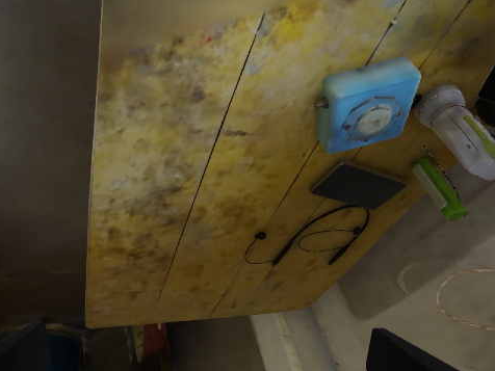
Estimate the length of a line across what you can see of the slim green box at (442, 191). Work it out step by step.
Real size ≈ 10.7 cm
Opposite edges: (419, 159), (461, 218)
Apparent size = √((461 − 419)² + (218 − 159)²) = 72 px
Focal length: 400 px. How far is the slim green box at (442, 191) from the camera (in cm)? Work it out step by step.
Depth = focal length × real size / apparent size = 400 × 10.7 / 72 = 59.4 cm
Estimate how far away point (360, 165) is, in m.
0.611
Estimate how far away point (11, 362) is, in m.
0.091
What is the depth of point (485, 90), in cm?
34.5
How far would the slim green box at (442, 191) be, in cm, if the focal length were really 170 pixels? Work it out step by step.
Depth = focal length × real size / apparent size = 170 × 10.7 / 72 = 25.3 cm
